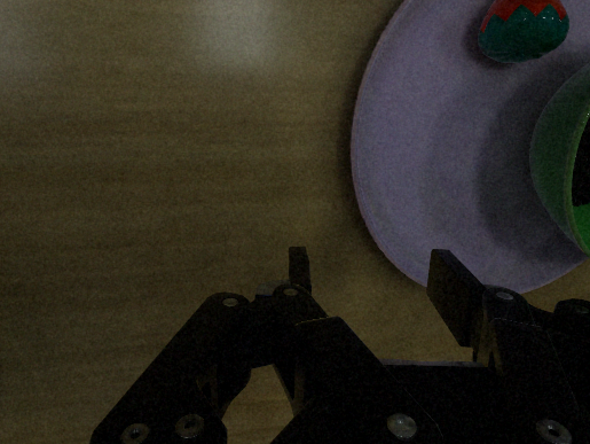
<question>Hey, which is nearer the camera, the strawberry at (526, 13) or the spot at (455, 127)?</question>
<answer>The strawberry at (526, 13)</answer>
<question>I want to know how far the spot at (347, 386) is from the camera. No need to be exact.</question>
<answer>0.08 metres</answer>
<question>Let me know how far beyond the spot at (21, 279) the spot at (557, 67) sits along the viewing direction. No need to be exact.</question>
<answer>0.04 metres</answer>
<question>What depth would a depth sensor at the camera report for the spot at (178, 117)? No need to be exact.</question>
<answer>0.23 metres</answer>
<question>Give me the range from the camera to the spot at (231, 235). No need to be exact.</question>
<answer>0.26 metres</answer>
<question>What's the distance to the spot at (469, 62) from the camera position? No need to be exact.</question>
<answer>0.26 metres</answer>
